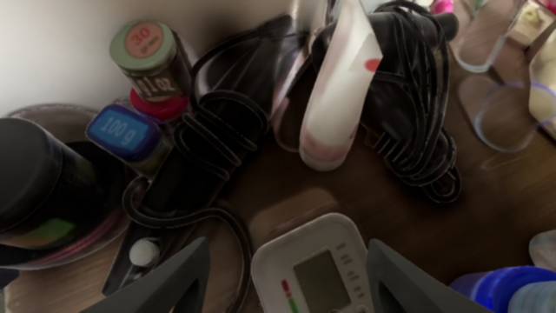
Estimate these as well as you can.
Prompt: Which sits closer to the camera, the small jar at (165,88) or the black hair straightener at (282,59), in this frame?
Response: small jar

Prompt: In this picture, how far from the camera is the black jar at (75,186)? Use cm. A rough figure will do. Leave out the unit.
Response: 22

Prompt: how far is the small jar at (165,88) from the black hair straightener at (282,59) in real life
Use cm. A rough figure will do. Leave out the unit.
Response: 14

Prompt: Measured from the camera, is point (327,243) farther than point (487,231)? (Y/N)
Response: N

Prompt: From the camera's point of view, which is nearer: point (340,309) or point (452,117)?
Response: point (340,309)

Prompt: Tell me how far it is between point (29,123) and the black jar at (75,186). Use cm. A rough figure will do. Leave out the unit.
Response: 5

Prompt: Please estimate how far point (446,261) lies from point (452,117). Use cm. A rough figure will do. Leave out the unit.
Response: 16

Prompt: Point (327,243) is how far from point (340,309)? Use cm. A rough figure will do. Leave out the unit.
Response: 5

